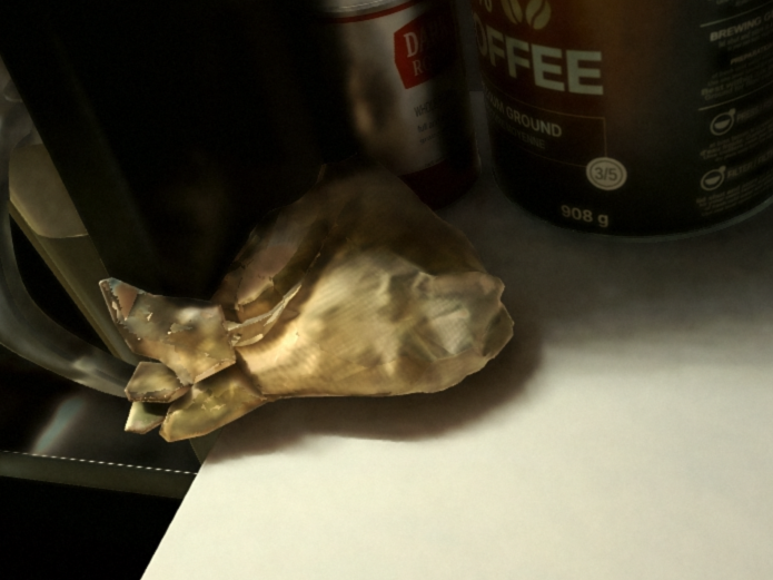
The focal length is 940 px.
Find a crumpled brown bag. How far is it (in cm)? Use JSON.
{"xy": [353, 261], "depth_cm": 39.4}
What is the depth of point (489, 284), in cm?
40.1
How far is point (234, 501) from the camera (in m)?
0.384
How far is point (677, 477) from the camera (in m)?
0.352
